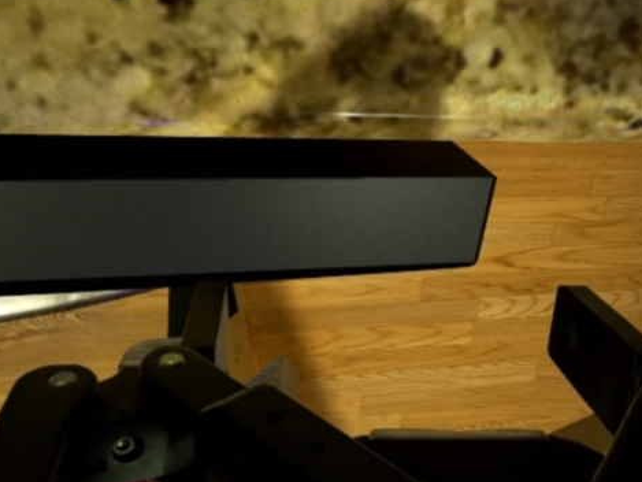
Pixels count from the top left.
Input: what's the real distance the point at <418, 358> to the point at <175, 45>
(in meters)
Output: approx 1.257 m
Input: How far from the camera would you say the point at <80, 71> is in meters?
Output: I'd estimate 0.162 m.
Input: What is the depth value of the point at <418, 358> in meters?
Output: Its depth is about 1.356 m.
